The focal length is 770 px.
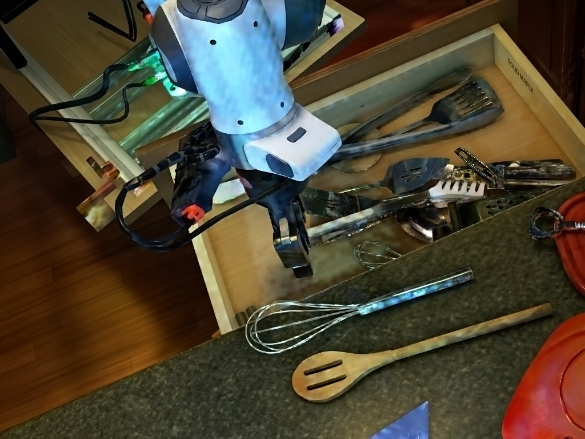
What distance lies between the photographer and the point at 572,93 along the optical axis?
192.5 centimetres

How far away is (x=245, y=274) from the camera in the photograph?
1201 millimetres

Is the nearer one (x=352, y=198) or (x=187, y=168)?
(x=187, y=168)

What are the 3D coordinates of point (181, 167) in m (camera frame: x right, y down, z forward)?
(-0.118, -0.056, 0.820)

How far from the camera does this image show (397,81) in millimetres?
1277

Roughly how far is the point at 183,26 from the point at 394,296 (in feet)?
1.336

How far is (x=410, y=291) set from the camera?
910 mm

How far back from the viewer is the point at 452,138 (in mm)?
1253

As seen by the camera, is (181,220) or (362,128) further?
(362,128)

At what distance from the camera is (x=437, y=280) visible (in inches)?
35.84

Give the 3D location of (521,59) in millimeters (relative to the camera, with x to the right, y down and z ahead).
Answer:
(363, -253, 1218)

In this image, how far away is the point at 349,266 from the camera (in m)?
1.163

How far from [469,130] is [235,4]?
2.181 ft

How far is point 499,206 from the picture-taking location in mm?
1102

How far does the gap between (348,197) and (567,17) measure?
0.866 m

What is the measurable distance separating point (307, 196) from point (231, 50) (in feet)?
1.729

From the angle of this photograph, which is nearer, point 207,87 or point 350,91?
point 207,87
